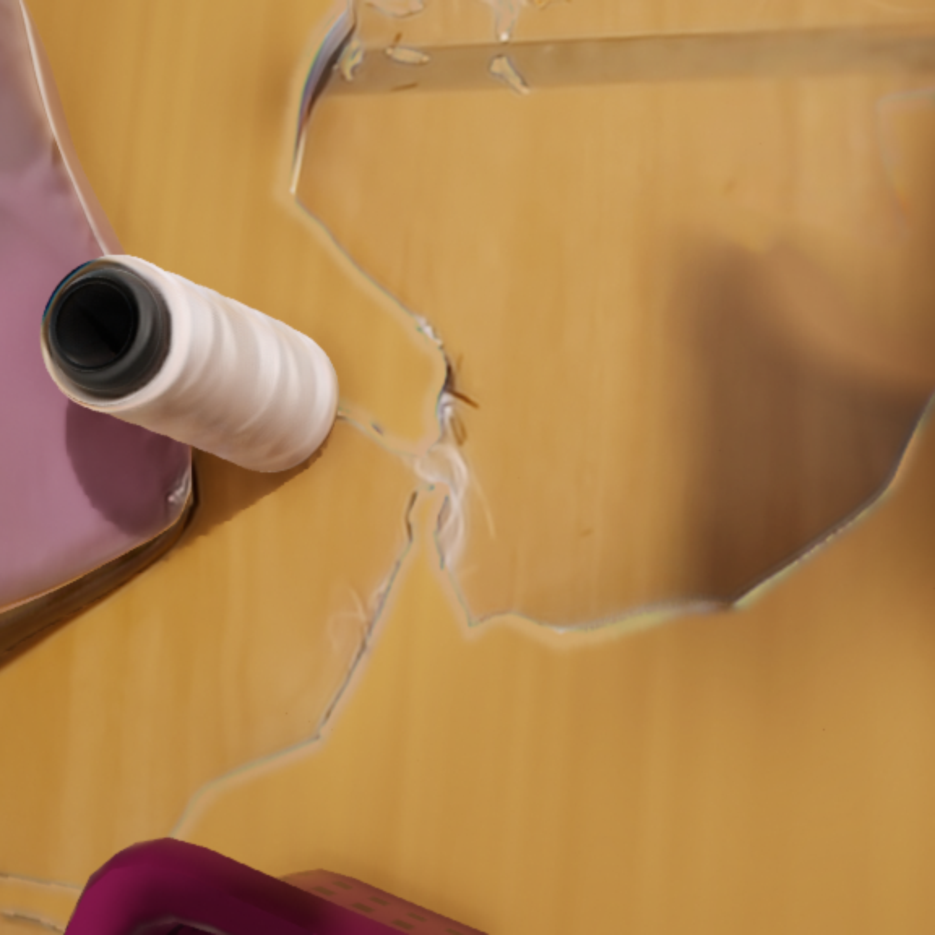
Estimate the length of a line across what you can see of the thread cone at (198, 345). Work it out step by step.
Physical size ≈ 4.1 cm
Endpoints: (160, 434), (220, 294)
Size in the image = sqrt((220 - 160)^2 + (434 - 294)^2) = 152 px
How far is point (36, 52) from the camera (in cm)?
32.4
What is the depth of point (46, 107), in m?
0.32
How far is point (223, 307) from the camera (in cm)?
25.8
